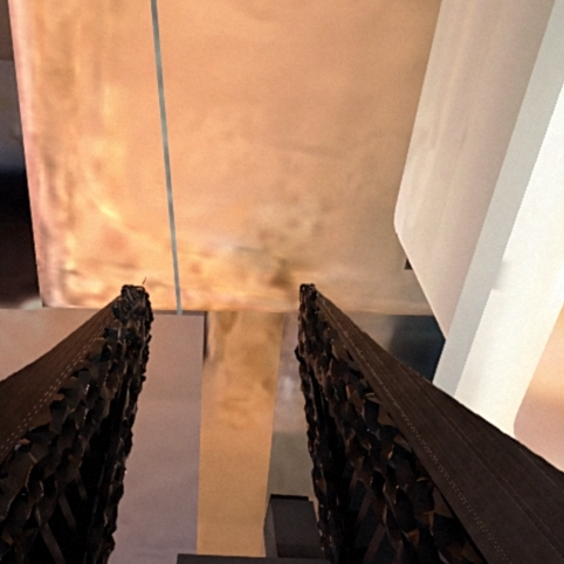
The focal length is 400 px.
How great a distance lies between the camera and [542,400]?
0.489 feet

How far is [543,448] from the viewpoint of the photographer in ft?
0.438

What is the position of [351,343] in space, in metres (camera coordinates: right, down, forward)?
(0.011, 0.009, 0.073)

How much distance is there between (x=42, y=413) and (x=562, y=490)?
5.7 centimetres

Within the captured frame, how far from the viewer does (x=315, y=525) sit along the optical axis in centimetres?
41.0

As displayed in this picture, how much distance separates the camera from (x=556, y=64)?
0.077 metres

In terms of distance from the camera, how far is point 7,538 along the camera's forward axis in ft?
0.139

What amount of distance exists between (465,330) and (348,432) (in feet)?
0.178

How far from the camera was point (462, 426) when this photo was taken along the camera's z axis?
2.14 inches

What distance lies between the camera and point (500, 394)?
0.111 m

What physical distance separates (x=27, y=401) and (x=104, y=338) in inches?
0.80

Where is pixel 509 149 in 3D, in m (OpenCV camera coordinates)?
(0.050, -0.031, 0.090)

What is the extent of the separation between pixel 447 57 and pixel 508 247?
114mm

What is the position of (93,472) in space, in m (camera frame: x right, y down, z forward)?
(-0.036, 0.034, 0.078)

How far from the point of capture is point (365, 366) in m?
0.066

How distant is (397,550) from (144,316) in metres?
0.067

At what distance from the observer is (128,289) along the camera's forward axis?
0.084 meters

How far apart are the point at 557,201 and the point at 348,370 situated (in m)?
0.057
